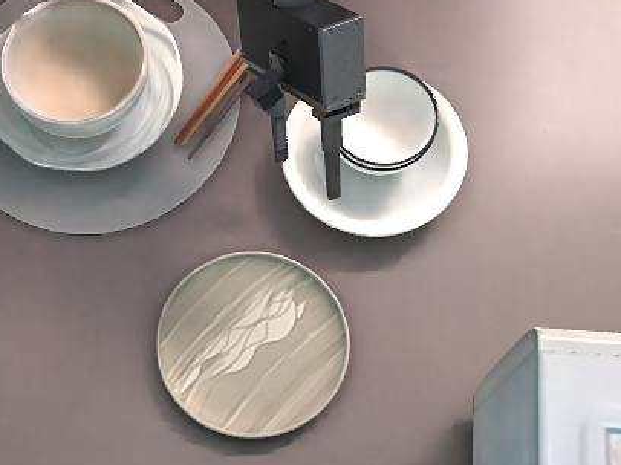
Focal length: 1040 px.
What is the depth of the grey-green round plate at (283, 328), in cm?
111.1
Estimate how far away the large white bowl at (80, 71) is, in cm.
112.5
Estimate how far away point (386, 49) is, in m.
1.193
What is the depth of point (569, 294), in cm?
109.7
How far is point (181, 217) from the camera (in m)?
1.149
